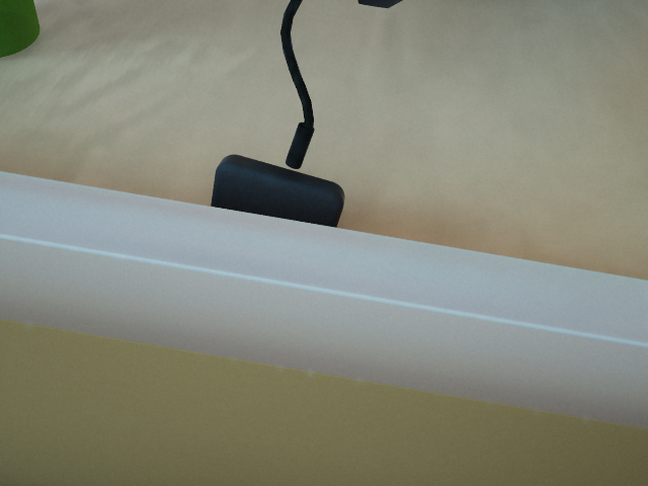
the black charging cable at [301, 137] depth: 18.8 centimetres
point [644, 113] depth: 33.7 centimetres
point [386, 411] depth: 23.6 centimetres
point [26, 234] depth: 15.3 centimetres
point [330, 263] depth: 15.7 centimetres
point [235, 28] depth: 35.1 centimetres
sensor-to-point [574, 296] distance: 15.9 centimetres
